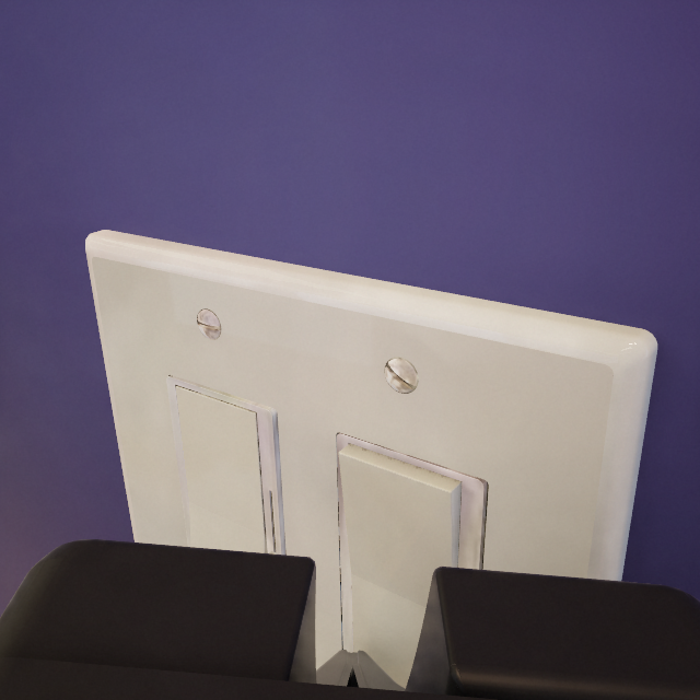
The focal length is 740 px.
(1) what's the side-to-side gap from the fingers to point (382,168)
(in cm)
Solution: Lining my fingers up with point (382,168) takes a sideways move of 0.5 centimeters right.
(2) Estimate how much forward motion is left before the fingertips draw even with point (381,308). (in cm)
Solution: The forward offset of point (381,308) from the gripper's fingertips along the tool axis is 0.7 centimeters.
(3) How far should I advance the hand so its fingertips are level with point (370,199)? (in cm)
Solution: Measured along the approach axis, the fingertips are short of point (370,199) by 1.5 centimeters.
(4) Is point (381,308) on the gripper's line, within 5 centimeters?
Solution: No.
